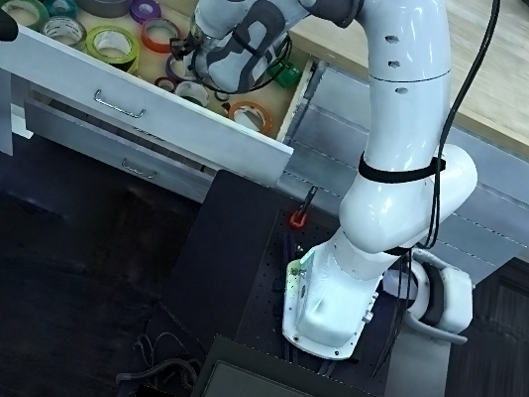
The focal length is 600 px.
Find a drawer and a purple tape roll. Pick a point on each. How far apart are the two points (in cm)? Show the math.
Drawer: at (481, 246), depth ~ 187.1 cm
Purple tape roll: at (151, 3), depth ~ 148.8 cm
Difference across the image ~ 109.9 cm
Depth difference = 187.1 - 148.8 = 38.3 cm
Distance = sqrt(difference across the image**2 + depth difference**2) = sqrt(109.9**2 + 38.3**2) = 116.4 cm
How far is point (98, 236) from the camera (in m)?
1.953
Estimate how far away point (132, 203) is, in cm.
204.8
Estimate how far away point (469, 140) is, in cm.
154.8
